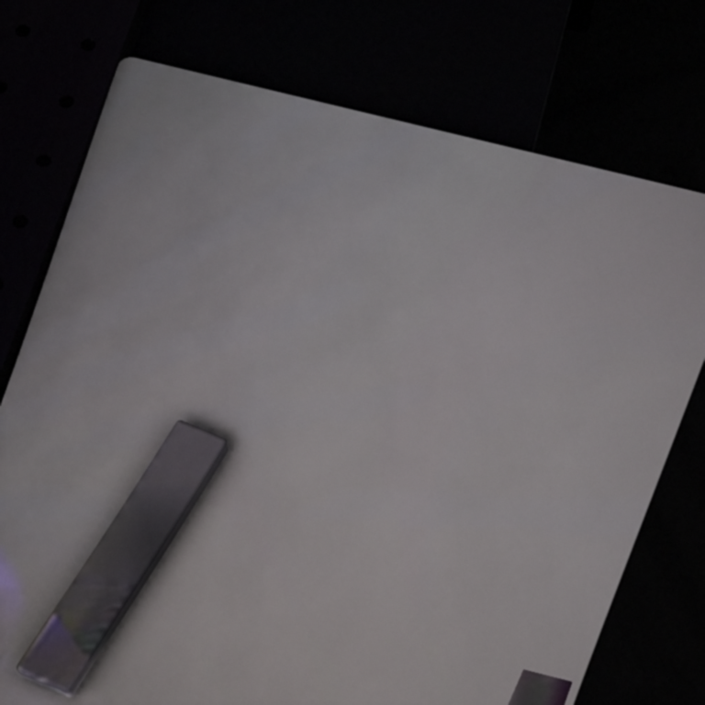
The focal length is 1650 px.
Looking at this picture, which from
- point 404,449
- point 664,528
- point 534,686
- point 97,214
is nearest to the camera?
point 534,686

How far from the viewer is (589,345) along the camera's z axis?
559mm

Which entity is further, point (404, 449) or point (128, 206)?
point (128, 206)

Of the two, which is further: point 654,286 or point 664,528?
point 664,528

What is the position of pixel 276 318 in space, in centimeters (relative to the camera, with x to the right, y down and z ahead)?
(-2.6, -1.2, 56.4)

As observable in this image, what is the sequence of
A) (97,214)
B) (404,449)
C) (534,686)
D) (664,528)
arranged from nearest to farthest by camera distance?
(534,686) → (404,449) → (97,214) → (664,528)

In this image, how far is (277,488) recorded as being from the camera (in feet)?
1.767

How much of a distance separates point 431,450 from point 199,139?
0.144 m

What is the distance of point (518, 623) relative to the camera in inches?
20.45

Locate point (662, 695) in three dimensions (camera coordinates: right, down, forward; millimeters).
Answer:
(260, 287, 1387)

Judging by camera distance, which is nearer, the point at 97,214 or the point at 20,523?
the point at 20,523

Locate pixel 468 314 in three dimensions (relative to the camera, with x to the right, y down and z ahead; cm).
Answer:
(4.0, -1.3, 56.4)

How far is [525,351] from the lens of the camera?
1.831ft

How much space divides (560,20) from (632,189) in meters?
0.082

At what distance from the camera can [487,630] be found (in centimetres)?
51.9

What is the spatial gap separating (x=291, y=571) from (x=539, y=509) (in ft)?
0.270

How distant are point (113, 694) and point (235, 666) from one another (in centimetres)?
3.8

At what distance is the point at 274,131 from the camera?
59.5 centimetres

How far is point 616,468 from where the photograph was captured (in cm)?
54.0

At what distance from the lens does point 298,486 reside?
53.9cm

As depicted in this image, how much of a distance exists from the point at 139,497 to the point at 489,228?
0.155m

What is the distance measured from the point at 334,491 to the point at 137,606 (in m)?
0.073

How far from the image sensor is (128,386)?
1.818 ft
